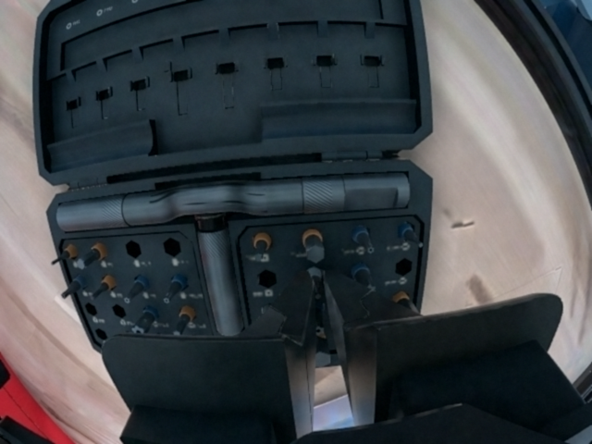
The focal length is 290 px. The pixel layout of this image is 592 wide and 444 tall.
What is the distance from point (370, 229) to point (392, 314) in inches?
2.04

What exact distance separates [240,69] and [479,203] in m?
0.12

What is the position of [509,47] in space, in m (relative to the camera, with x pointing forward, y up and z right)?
(0.098, 0.086, 0.105)

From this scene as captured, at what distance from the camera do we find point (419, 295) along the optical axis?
11.1 cm

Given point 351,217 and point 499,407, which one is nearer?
point 499,407

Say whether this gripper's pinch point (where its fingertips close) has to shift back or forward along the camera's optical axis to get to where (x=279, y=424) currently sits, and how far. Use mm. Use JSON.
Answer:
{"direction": "back", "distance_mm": 70}

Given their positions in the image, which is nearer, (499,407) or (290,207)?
(499,407)

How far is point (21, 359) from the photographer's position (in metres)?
0.15

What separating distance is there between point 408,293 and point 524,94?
116mm

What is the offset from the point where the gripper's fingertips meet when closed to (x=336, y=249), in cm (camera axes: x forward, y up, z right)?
(-0.1, 1.5, 0.7)

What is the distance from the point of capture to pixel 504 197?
0.393 feet

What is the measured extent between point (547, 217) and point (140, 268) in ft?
0.69

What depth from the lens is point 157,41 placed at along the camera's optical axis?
0.281 ft

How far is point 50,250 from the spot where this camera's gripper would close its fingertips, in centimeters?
14.5

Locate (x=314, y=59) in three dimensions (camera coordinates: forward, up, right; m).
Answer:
(0.092, 0.058, 0.007)

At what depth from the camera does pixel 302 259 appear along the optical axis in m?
0.11

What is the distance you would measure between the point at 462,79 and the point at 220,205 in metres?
0.12

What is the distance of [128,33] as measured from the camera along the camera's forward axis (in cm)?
8.6

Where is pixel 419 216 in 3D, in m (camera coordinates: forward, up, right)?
(0.102, 0.002, 0.046)

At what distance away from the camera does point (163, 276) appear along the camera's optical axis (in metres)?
0.11

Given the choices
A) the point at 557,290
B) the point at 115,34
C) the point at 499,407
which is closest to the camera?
the point at 499,407

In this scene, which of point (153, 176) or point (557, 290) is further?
point (557, 290)

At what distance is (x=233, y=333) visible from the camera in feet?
0.36

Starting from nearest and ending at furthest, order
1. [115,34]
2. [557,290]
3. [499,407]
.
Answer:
1. [499,407]
2. [115,34]
3. [557,290]

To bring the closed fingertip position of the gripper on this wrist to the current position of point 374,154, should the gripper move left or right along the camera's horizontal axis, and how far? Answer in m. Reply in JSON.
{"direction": "right", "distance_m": 0.019}

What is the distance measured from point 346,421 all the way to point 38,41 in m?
0.25

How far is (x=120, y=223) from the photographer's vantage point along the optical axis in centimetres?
9.6
